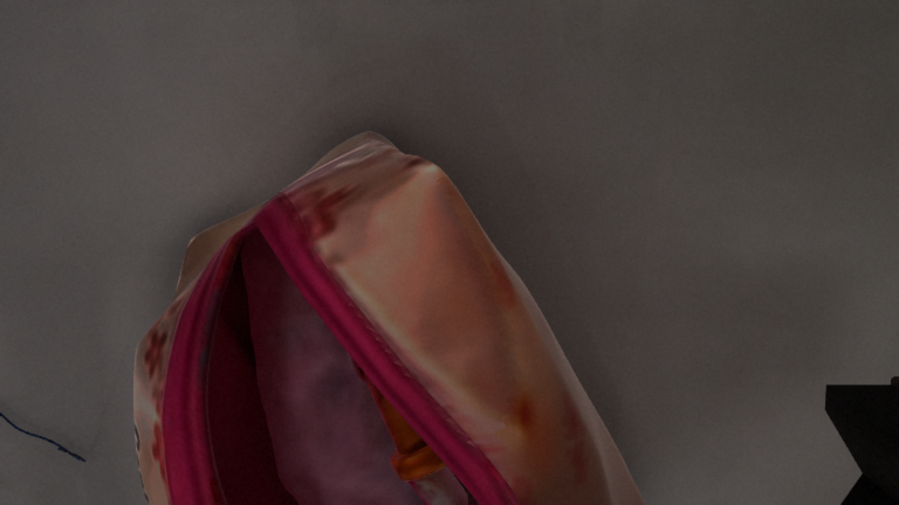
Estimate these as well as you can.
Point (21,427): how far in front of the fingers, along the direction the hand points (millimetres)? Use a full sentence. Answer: Moving straight along its axis, the tool tip reaches the level of point (21,427) after 140 mm.
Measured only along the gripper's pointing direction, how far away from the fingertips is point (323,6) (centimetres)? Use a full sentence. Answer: The forward offset of point (323,6) from the gripper's fingertips along the gripper's axis is 10.5 cm.
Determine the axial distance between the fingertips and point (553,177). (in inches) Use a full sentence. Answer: Counting only the direction the gripper points, point (553,177) is ahead of the jaw tips by 4.6 in.
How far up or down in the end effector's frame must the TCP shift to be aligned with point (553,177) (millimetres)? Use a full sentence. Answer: The TCP, moving up or down in the tool frame to center on point (553,177), needs to go 27 mm up.
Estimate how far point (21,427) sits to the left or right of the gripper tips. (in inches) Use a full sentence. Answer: The sideways correction needed to align the end effector with point (21,427) is 4.6 in left.
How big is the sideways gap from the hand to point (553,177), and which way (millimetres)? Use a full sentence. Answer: Measured sideways from the fingers, the position of point (553,177) is 30 mm right.
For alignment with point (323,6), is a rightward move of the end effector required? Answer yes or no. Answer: no
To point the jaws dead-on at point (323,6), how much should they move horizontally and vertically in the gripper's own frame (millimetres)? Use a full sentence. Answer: Aligning the claw with point (323,6) in the gripper's frame takes 25 mm left and 67 mm up.
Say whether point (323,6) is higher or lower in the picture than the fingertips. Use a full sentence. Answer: In the picture, point (323,6) appears higher than the fingertips.
